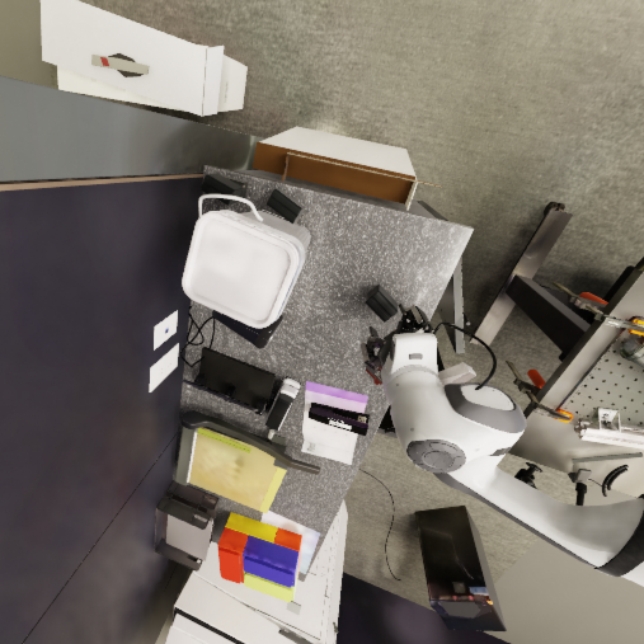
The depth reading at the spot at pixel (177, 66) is 1082 mm.
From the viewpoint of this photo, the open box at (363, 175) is 1013 mm away.
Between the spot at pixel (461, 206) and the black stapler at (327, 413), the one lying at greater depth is the spot at pixel (461, 206).
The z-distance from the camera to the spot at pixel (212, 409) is 1080 mm.
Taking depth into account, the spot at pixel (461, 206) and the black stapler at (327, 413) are 1093 mm apart.
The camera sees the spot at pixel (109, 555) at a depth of 867 mm.
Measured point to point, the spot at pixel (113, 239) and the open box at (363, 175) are 720 mm apart.
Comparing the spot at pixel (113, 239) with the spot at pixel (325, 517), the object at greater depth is the spot at pixel (325, 517).
